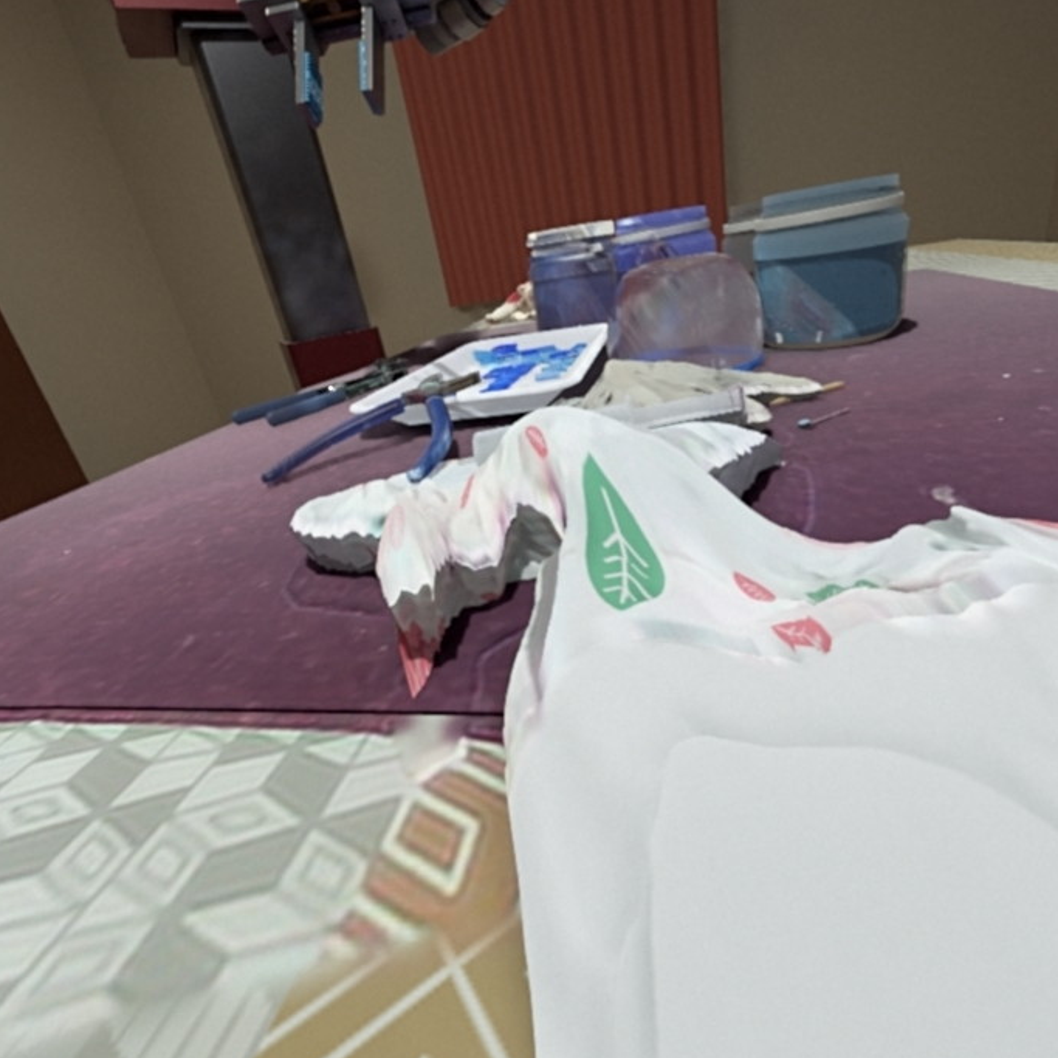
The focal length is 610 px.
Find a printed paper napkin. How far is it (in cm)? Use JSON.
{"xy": [906, 936], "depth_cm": 6.7}
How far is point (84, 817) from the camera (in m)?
0.13
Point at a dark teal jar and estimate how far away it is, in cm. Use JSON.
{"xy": [857, 234], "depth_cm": 40.8}
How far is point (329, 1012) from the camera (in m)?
0.09
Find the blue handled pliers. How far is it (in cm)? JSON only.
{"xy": [439, 411], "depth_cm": 34.5}
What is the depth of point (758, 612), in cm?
14.4
